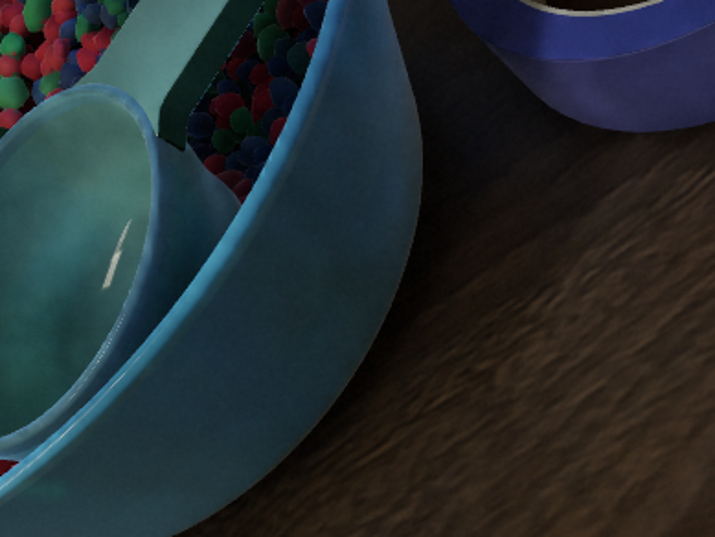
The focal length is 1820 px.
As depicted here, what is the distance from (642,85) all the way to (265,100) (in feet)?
0.215

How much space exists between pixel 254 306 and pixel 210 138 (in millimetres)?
66

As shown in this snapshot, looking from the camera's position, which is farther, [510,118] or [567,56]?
[510,118]

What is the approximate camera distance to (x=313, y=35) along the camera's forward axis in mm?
314

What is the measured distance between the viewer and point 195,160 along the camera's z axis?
0.948 ft

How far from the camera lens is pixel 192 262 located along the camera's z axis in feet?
0.911

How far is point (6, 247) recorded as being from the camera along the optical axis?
12.60 inches

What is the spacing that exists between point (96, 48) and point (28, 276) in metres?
0.057

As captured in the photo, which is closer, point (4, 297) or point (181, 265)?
point (181, 265)

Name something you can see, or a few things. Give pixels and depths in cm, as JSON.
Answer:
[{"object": "blue bowl", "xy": [263, 298], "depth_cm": 27.9}]

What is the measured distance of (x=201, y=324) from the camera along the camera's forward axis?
0.267 metres

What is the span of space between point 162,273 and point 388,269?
0.056 metres

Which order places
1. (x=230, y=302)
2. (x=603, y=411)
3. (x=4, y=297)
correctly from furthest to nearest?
(x=4, y=297), (x=603, y=411), (x=230, y=302)

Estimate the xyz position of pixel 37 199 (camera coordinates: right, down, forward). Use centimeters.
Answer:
(-5.6, -1.2, 31.9)

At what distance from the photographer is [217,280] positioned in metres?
0.264

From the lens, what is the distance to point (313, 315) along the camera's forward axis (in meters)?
0.296

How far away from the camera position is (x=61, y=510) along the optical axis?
28.6 centimetres

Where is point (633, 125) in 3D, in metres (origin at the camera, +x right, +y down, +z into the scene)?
(0.048, -0.025, 0.315)
